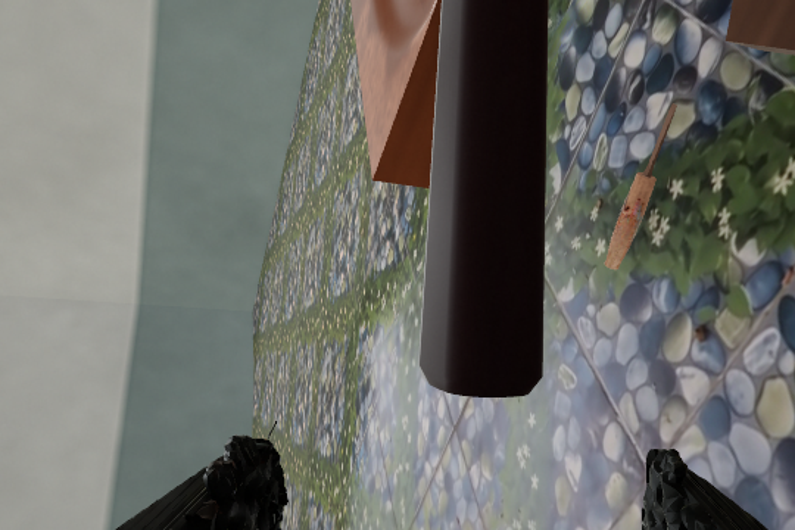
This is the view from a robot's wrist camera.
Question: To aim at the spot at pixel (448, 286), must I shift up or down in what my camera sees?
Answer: up

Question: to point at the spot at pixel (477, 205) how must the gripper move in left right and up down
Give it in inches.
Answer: 0.1 inches right / 1.2 inches up

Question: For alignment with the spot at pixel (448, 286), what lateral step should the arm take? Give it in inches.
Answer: 0.1 inches left

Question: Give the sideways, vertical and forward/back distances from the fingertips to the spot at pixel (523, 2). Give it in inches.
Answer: 0.4 inches right / 2.3 inches up / 1.7 inches forward

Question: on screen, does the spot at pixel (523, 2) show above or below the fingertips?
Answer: above

